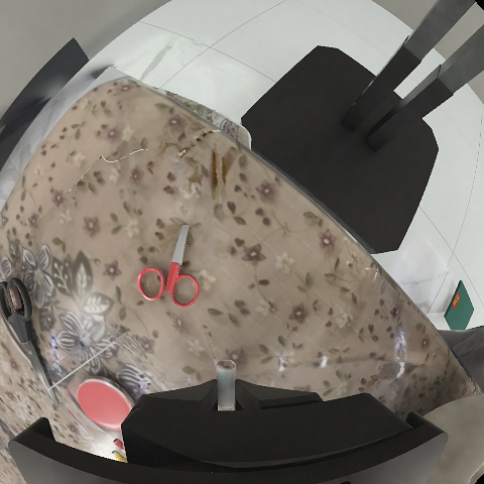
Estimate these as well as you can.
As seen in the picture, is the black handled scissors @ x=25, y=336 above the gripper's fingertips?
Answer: Yes.
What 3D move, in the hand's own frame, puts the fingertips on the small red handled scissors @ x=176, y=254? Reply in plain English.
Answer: In the tool frame, the offset from the fingertips to the small red handled scissors @ x=176, y=254 is 2.9 centimeters to the left, 7.9 centimeters up and 0.9 centimeters forward.
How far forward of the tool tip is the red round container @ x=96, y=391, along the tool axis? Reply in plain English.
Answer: The gripper's remaining advance to be level with the red round container is 1.0 centimeters.
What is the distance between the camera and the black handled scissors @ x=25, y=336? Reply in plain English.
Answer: The black handled scissors @ x=25, y=336 have a depth from the camera of 13.2 centimeters.
